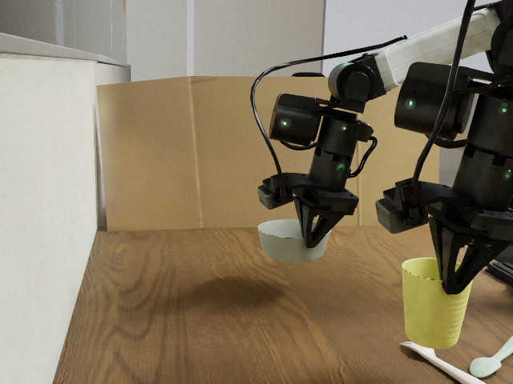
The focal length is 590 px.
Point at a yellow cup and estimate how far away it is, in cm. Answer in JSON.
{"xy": [432, 309], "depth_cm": 62.1}
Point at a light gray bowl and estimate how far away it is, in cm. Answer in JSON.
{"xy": [284, 248], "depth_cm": 90.9}
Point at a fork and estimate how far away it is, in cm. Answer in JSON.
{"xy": [470, 379], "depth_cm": 69.2}
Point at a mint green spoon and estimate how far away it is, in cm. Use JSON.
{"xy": [478, 371], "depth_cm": 72.1}
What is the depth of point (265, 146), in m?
1.366
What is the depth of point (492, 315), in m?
0.910
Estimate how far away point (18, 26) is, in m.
0.680
